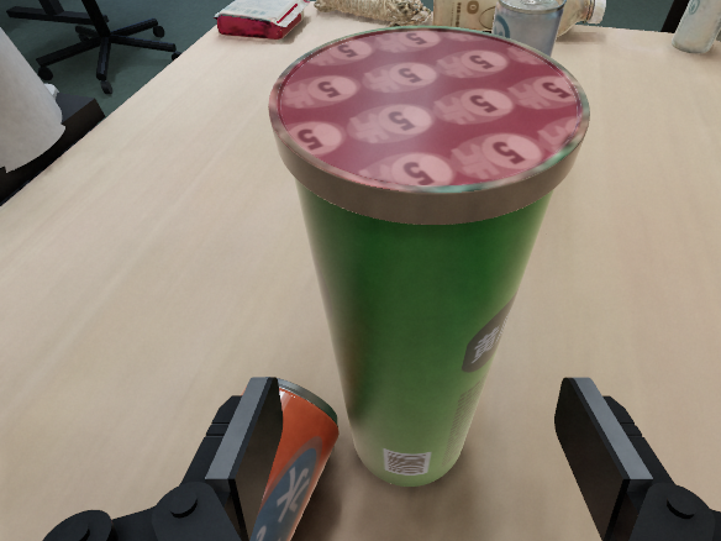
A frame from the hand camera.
<question>Need the left-right offset of point 26,357 wrt the fingertips.</question>
<answer>25.1 cm to the left</answer>
<question>how much further forward from the fingertips to point 26,357</question>
<answer>12.7 cm</answer>
<question>Give me the depth of point 716,308.</question>
<answer>31.3 cm</answer>
<question>Left or right: which way must the jaws travel to line up with point 716,308?</question>
<answer>right</answer>
